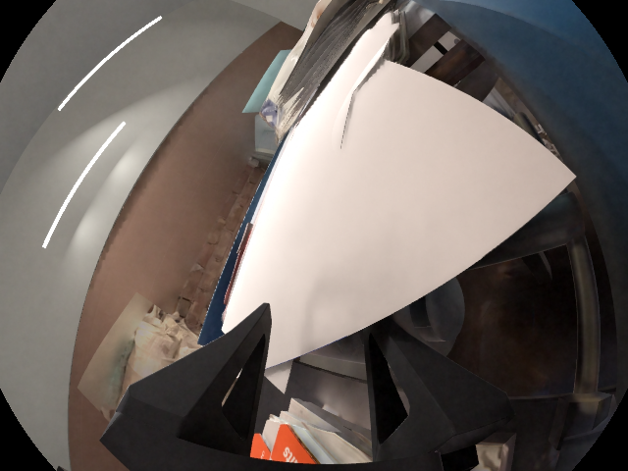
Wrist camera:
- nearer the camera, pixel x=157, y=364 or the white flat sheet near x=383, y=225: The white flat sheet near x=383, y=225.
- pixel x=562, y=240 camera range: 63 mm.
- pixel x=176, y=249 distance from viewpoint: 1519 mm.
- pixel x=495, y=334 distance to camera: 598 mm.
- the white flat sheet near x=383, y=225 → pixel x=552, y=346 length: 800 mm.
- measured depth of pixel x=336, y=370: 1261 mm.
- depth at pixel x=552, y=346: 393 mm.
